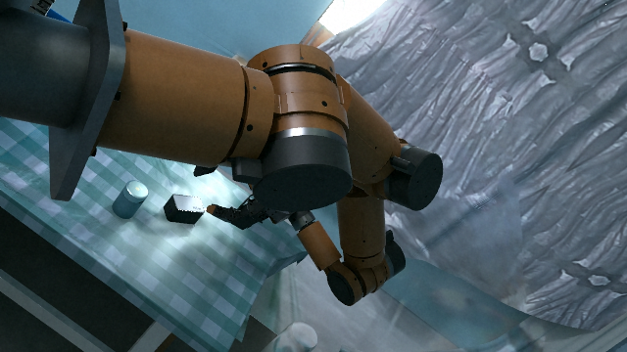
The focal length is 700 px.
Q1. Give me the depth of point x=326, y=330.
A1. 7.4 feet

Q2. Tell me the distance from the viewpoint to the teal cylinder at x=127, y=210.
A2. 4.1 feet

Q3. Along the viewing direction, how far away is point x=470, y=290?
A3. 6.7 feet

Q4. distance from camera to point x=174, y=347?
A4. 6.6 feet

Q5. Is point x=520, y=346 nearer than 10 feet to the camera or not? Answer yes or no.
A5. Yes

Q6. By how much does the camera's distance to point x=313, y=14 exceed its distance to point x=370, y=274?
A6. 1.5 feet

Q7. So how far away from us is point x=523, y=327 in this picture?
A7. 6.6 feet

